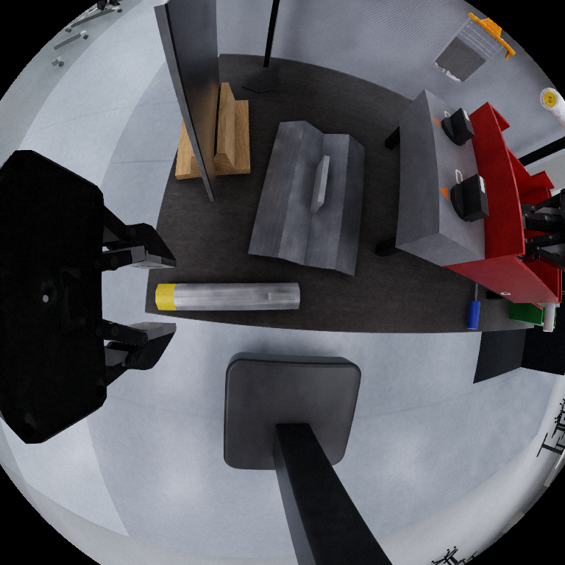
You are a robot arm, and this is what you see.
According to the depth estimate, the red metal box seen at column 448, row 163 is 14.5 cm from the camera.
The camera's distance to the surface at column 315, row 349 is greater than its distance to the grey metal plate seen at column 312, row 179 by 86.7 cm.
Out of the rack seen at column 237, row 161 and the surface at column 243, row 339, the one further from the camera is the surface at column 243, row 339.
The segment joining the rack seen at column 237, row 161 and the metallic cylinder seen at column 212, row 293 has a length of 13.9 cm.
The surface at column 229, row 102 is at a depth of 19.7 cm.
